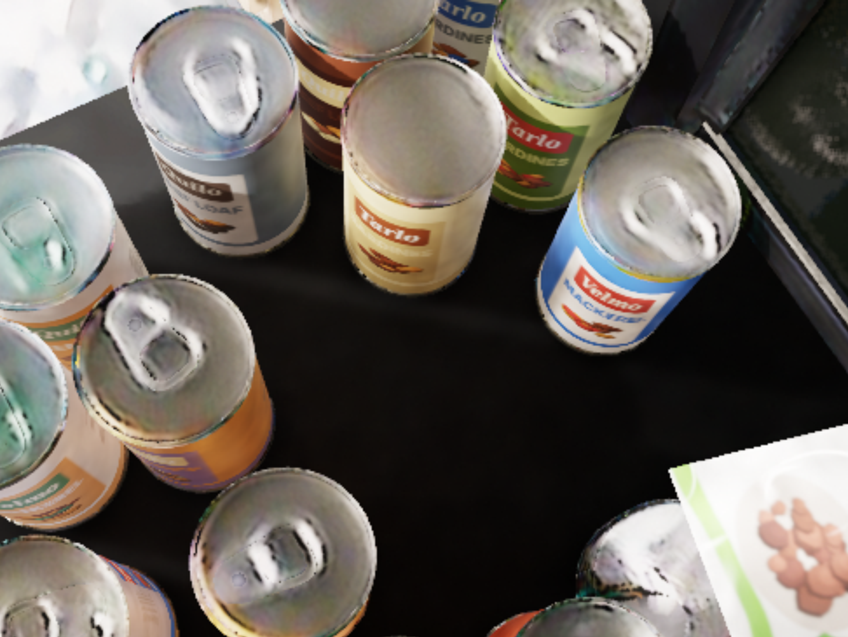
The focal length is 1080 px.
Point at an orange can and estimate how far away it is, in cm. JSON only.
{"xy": [140, 339], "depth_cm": 32.3}
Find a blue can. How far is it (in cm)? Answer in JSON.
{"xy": [611, 248], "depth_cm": 34.4}
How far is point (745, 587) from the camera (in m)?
0.33
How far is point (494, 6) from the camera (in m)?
0.38
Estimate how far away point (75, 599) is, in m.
0.30
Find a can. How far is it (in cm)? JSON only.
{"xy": [290, 583], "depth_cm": 31.1}
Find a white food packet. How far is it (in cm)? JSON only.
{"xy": [847, 599], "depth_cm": 32.3}
